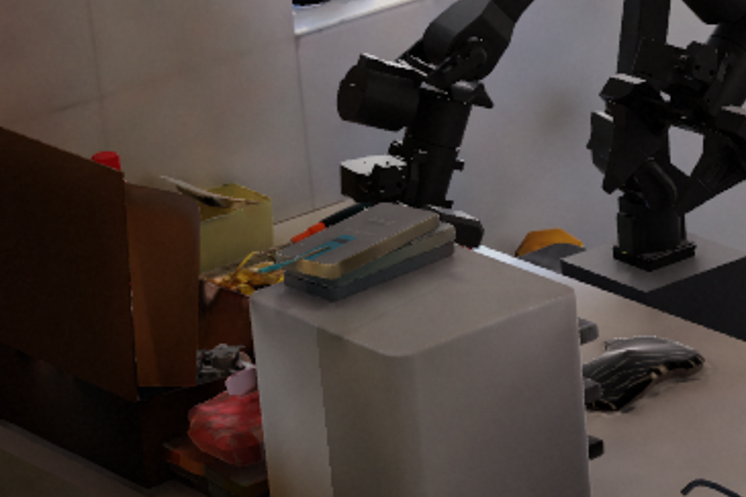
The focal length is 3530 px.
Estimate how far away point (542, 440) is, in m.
2.973
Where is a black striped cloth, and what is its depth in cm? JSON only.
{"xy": [628, 367], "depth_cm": 332.6}
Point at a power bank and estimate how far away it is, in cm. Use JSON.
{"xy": [297, 281], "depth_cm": 300.9}
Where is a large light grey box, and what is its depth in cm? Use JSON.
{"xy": [469, 440], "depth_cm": 292.1}
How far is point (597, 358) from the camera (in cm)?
336.2
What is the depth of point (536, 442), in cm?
296.9
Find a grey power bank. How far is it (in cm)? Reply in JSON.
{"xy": [377, 230], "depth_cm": 302.7}
